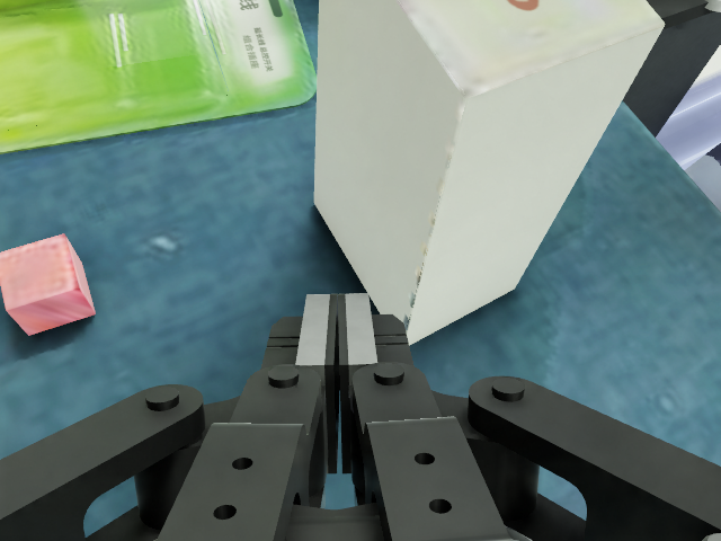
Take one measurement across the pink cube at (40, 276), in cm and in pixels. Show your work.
Actual size: about 4.7 cm
Edges: (31, 243), (55, 326)
Size in the image = sqrt((55 - 31)^2 + (326 - 243)^2) = 86 px
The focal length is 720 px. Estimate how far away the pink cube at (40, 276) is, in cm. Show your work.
Depth = focal length * actual size / size in the image = 720 * 4.7 / 86 = 39.3 cm
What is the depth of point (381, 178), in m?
0.323
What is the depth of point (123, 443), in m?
0.100
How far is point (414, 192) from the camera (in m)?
0.293
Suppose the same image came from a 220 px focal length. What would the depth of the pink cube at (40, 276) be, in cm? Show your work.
Depth = focal length * actual size / size in the image = 220 * 4.7 / 86 = 12.0 cm
